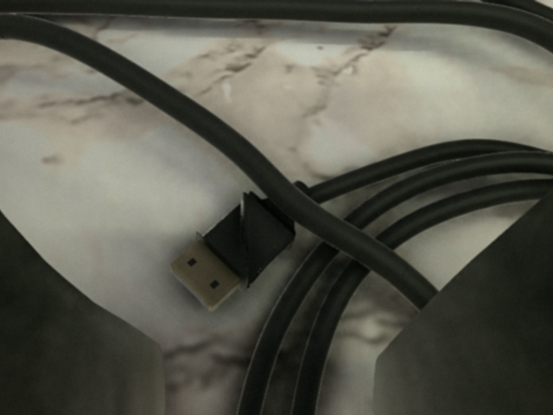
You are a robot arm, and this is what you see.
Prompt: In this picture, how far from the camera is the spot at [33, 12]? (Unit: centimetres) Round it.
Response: around 15 centimetres

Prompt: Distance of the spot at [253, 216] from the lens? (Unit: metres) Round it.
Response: around 0.12 metres

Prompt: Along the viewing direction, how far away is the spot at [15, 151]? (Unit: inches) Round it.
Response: around 5 inches

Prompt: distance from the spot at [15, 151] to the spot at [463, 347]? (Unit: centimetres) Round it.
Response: around 13 centimetres

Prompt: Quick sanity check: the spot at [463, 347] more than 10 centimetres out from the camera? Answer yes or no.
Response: no

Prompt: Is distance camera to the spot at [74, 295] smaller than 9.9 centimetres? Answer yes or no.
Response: yes

